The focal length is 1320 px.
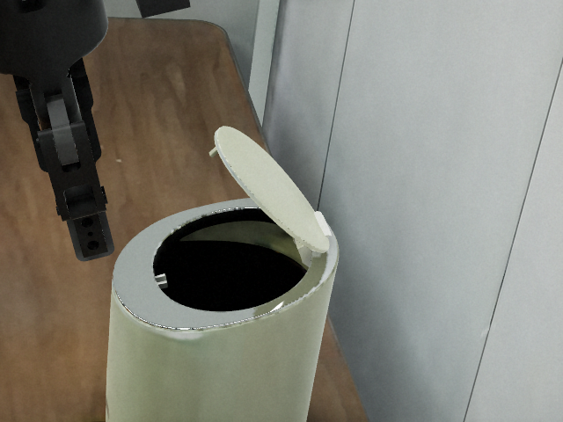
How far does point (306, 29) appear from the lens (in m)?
1.388

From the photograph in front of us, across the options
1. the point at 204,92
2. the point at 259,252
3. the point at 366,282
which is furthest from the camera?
the point at 204,92

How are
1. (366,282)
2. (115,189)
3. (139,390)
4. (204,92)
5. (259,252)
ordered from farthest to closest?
(204,92) → (366,282) → (115,189) → (259,252) → (139,390)

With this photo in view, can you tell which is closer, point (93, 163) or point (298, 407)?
point (93, 163)

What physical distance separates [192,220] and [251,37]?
0.662 meters

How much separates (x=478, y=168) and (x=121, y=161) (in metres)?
0.353

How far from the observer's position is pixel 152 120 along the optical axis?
124.8 centimetres

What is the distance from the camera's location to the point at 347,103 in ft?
4.149

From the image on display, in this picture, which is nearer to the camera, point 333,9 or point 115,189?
point 115,189

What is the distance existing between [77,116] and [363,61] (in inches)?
22.20

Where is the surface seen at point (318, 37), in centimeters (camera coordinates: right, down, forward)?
(3.7, -17.8, 135.0)

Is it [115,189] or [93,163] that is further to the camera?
[115,189]

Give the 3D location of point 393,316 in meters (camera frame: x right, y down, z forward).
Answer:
(0.099, 0.093, 1.160)

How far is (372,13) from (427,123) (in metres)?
0.164

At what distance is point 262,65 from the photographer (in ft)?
5.126

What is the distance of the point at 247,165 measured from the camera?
77.8 cm

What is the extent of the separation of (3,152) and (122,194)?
0.395ft

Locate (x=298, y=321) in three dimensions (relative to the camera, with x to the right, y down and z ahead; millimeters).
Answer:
(10, 66, 783)

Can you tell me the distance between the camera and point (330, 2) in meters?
1.308

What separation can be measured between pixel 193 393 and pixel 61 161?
7.50 inches

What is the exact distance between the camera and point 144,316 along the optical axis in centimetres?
77.9

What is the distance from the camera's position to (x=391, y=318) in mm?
1167

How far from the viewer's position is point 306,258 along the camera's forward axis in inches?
32.01
